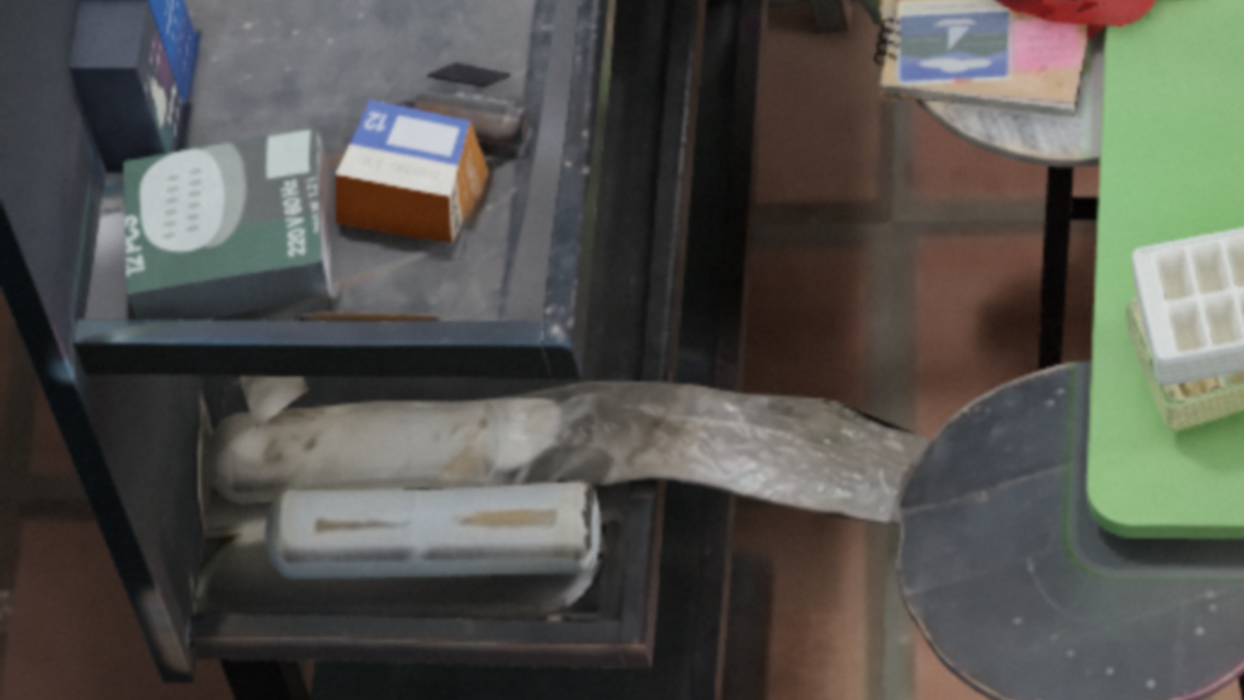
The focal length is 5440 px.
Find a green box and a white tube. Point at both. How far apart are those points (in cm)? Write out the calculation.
Green box: pixel (218, 230), depth ≈ 379.3 cm
White tube: pixel (414, 529), depth ≈ 412.6 cm
Offset in the image plane ≈ 24.8 cm
Depth offset = 412.6 - 379.3 = 33.3 cm
Straight-line distance = √(offset in the image plane² + depth offset²) = √(24.8² + 33.3²) = 41.5 cm
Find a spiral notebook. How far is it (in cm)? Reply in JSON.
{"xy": [998, 51], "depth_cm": 434.5}
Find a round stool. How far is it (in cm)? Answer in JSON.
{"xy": [1167, 607], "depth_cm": 408.6}
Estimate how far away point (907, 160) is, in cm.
509.7
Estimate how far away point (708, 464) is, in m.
4.169
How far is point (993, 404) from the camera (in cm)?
419.1
